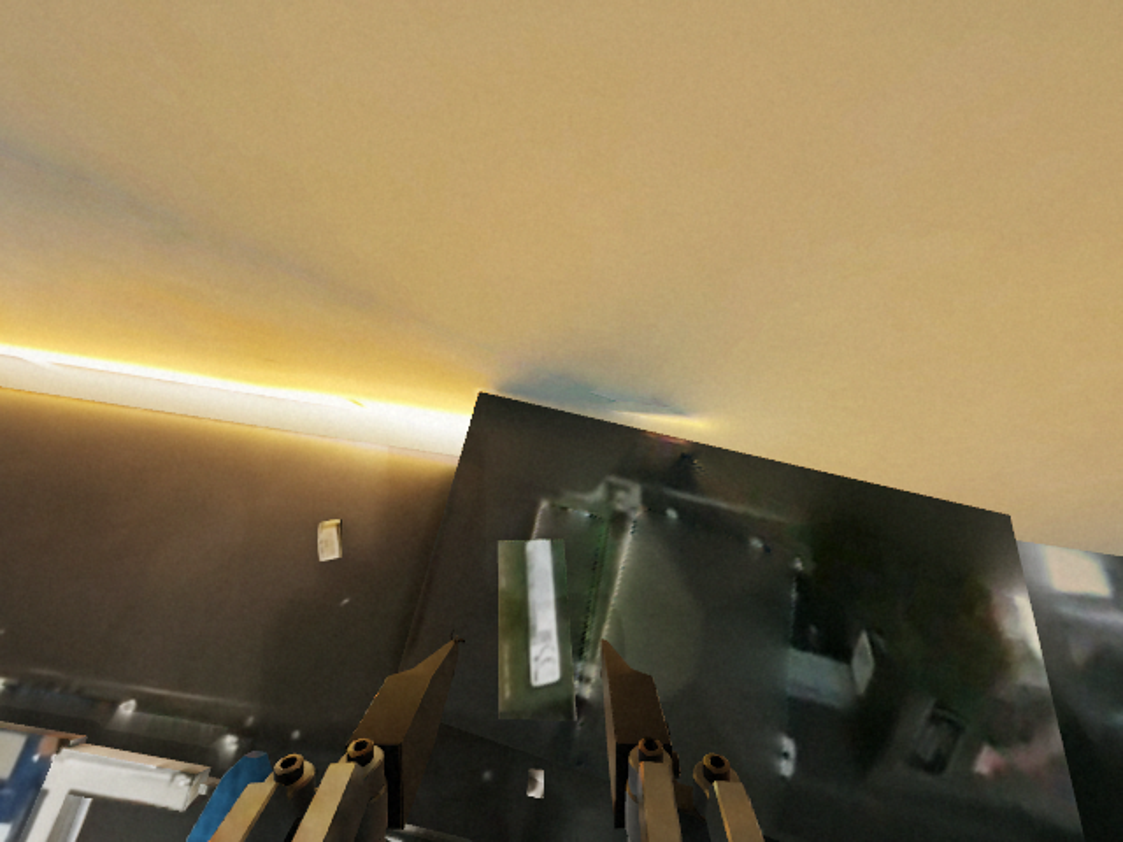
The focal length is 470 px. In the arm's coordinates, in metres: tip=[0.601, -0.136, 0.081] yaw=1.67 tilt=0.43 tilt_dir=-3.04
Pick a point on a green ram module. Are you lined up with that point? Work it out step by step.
Green ram module: pixel (539, 632)
Going straight down, the gripper lands at: (531, 642)
Offset right in the image: about 0.002 m
Offset up in the image: about 0.004 m
Image right, in the arm's axes = (cos(yaw), sin(yaw)) = (cos(1.67), sin(1.67)) = (-0.099, 0.995)
Image up, in the arm's axes = (-sin(yaw), cos(yaw)) = (-0.995, -0.099)
Move = offset right * image right + offset up * image up = 0.002 * (-0.099, 0.995) + 0.004 * (-0.995, -0.099) = (-0.004, 0.002) m
Target = tip + move = (0.601, -0.136) + (-0.004, 0.002) = (0.597, -0.134) m
Length of the move = sqrt((-0.004)^2 + 0.002^2) = 0.004 m
Lined up (within 0.02 m)? 0.004 < 0.02, so yes
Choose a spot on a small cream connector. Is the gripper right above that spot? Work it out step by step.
Small cream connector: pixel (329, 551)
Going straight down, the gripper lands at: (531, 642)
Offset right in the image: about -0.103 m
Offset up in the image: about 0.038 m
Image right, in the arm's axes = (cos(yaw), sin(yaw)) = (cos(1.67), sin(1.67)) = (-0.099, 0.995)
Image up, in the arm's axes = (-sin(yaw), cos(yaw)) = (-0.995, -0.099)
Move = offset right * image right + offset up * image up = -0.103 * (-0.099, 0.995) + 0.038 * (-0.995, -0.099) = (-0.028, -0.106) m
Target = tip + move = (0.601, -0.136) + (-0.028, -0.106) = (0.573, -0.242) m
Length of the move = sqrt((-0.028)^2 + (-0.106)^2) = 0.110 m
Lined up (within 0.02 m)? 0.110 >= 0.02, so no
